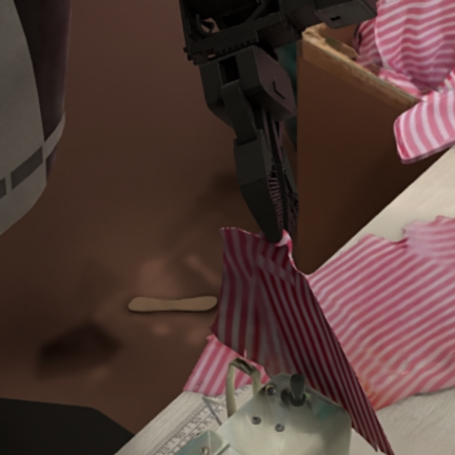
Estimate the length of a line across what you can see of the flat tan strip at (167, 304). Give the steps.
Physical size ≈ 14.1 cm
Endpoints: (128, 305), (216, 304)
Apparent size = √((216 - 128)² + (305 - 304)²) = 88 px
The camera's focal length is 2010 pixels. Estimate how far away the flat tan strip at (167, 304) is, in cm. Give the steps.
Depth = focal length · physical size / apparent size = 2010 · 14.1 / 88 = 322.1 cm
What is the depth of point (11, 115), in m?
1.81
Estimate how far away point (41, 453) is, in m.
2.67
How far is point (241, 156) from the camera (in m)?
1.73
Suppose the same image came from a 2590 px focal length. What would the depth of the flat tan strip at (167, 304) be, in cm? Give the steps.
Depth = focal length · physical size / apparent size = 2590 · 14.1 / 88 = 415.0 cm
